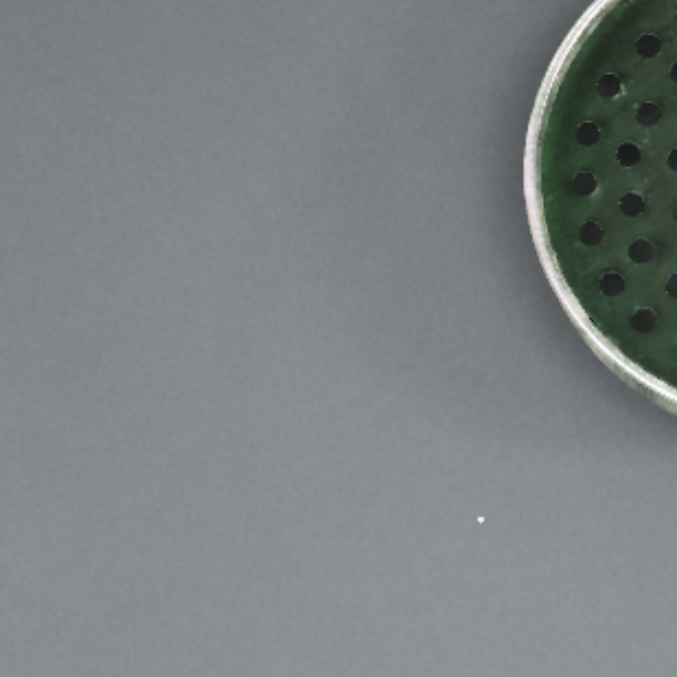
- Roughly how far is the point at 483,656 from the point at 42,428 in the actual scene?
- about 8.9 cm
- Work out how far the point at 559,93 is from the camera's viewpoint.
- about 60.7 cm
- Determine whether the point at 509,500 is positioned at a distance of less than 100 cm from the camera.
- yes
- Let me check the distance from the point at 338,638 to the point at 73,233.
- about 8.9 cm
